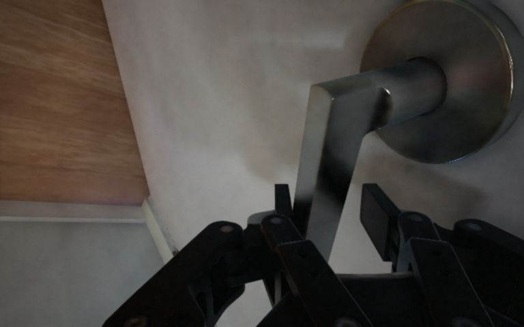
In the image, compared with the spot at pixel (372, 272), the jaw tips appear higher.
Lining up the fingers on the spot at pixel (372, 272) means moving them 3.9 centimeters to the right and 6.2 centimeters down.
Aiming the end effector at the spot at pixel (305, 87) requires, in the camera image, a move up.
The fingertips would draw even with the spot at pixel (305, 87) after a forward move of 6.3 centimeters.
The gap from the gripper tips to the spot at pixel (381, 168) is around 3.7 centimeters.
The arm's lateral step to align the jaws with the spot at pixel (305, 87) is 0.5 centimeters to the left.
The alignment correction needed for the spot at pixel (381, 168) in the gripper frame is 3.3 centimeters to the right and 1.4 centimeters up.
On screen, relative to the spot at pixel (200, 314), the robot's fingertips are higher.
